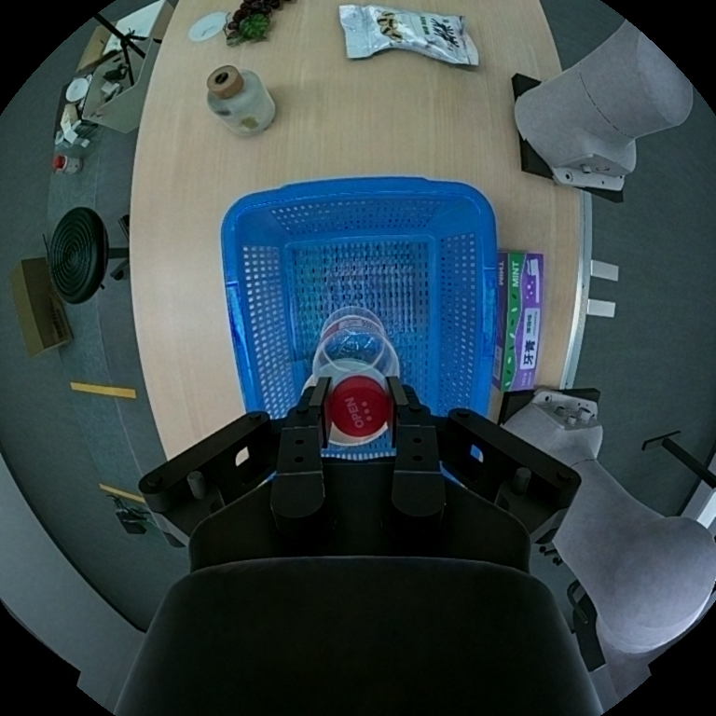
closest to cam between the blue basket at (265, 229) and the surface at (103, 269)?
The nearer one is the blue basket at (265, 229).
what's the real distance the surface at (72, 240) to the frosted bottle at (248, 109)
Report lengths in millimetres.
855 millimetres or so.
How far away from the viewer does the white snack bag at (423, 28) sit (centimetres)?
The depth is 22.1 centimetres.
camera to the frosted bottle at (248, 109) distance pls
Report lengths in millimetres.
Looks like 245 millimetres.
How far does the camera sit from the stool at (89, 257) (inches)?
Estimated at 23.5 inches.
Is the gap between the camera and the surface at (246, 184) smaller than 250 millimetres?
Nope.
